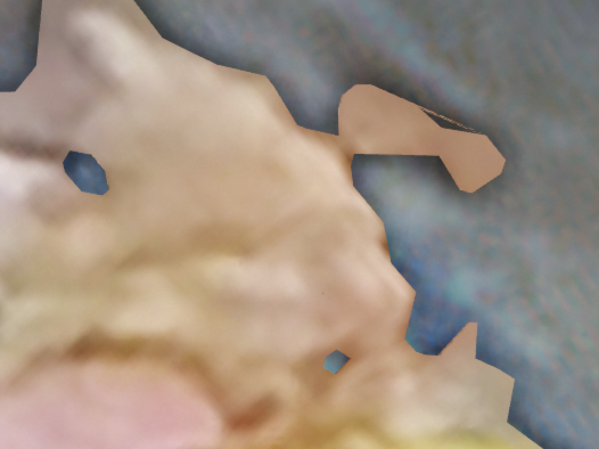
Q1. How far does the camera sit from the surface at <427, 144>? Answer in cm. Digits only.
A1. 16

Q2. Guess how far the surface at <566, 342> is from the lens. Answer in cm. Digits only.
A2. 18

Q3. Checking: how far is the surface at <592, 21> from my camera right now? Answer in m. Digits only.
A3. 0.16

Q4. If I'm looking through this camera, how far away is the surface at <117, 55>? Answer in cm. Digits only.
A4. 16

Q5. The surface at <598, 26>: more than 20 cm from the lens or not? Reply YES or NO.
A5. NO

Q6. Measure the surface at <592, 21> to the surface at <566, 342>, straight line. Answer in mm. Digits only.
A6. 45

